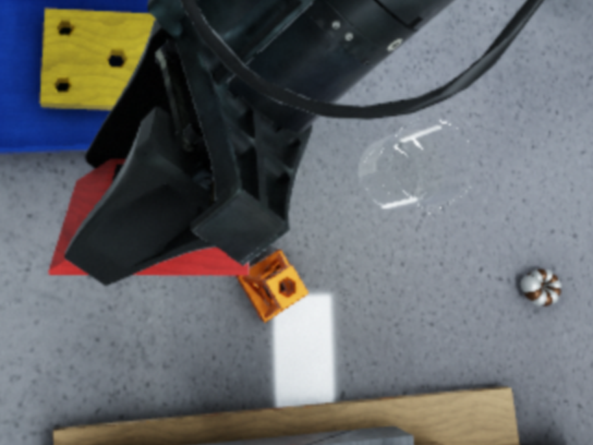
Query: How long is the clear beaker physically? [m]
Result: 0.070 metres
Query: Tell me the width of the clear beaker in the real world. [m]
Result: 0.046 metres
Query: How wide is the striped ball, so I know how far to open the claw? [m]
Result: 0.023 metres
Query: Where along the depth axis is the striped ball, counting from the camera? [m]
Result: 0.451 metres
